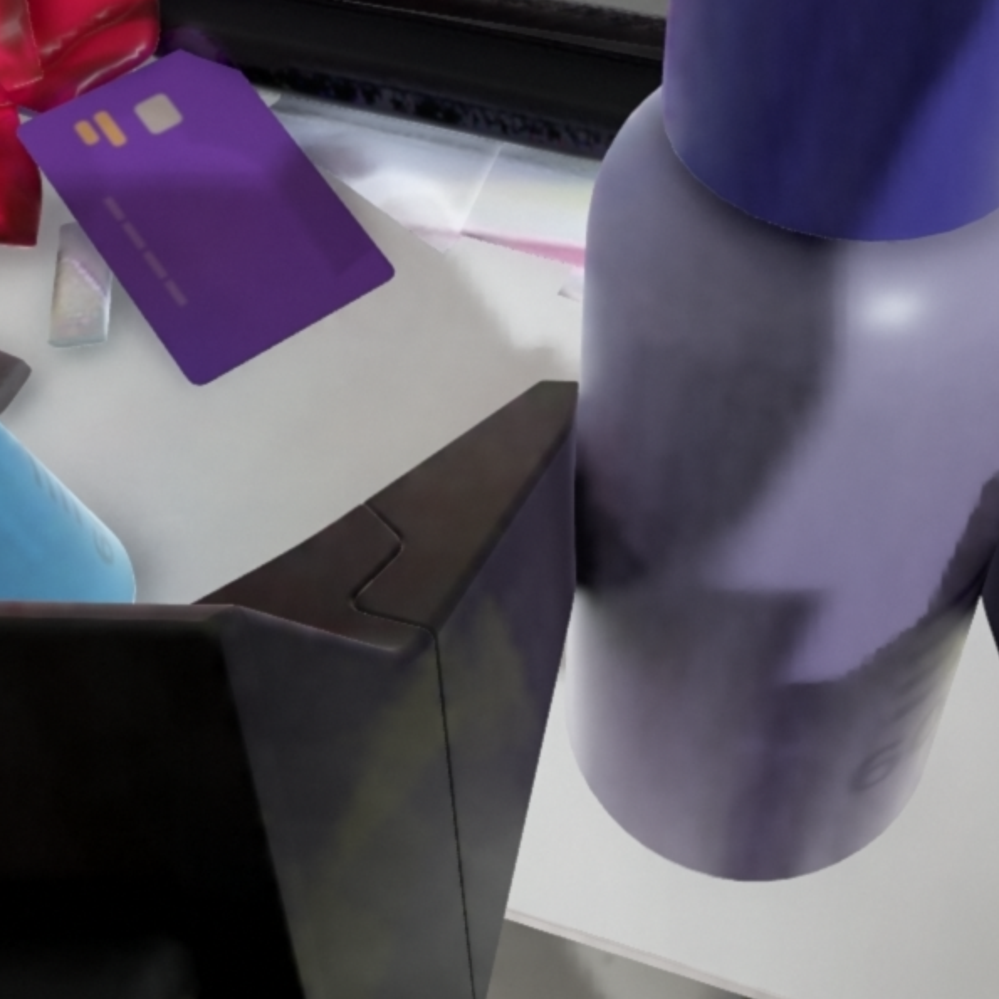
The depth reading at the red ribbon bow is 10.8 inches.
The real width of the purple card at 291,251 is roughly 2.1 inches.
